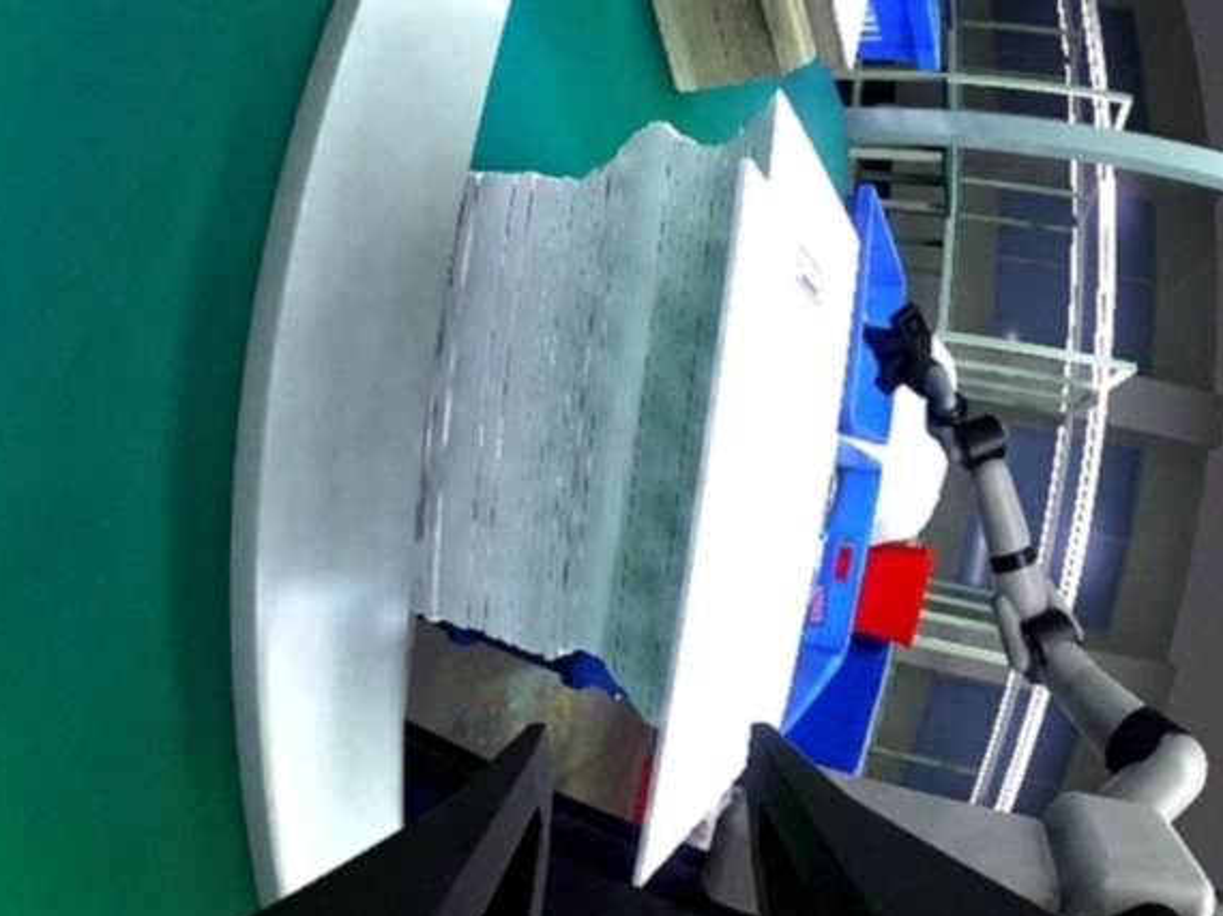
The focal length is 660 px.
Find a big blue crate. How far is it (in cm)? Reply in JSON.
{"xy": [859, 515], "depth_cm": 133.1}
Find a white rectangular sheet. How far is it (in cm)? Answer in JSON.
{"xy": [786, 423], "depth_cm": 15.9}
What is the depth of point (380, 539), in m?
0.184
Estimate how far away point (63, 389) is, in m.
0.103
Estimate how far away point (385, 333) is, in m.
0.171
